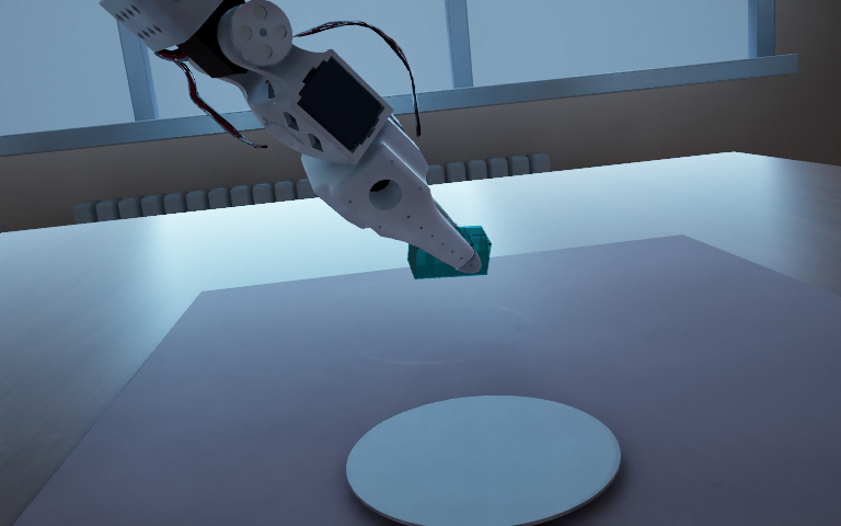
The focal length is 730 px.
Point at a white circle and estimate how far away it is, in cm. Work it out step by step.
Pixel: (496, 478)
Edge pixels: (347, 460), (620, 460)
Apparent size = 620 − 347 = 273 px
True size ≈ 8.9 cm
Distance = focal length × true size ÷ apparent size = 730 × 8.9 ÷ 273 = 23.8 cm
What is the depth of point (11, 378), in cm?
37.7
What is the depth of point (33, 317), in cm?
49.8
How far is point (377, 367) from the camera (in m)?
0.334
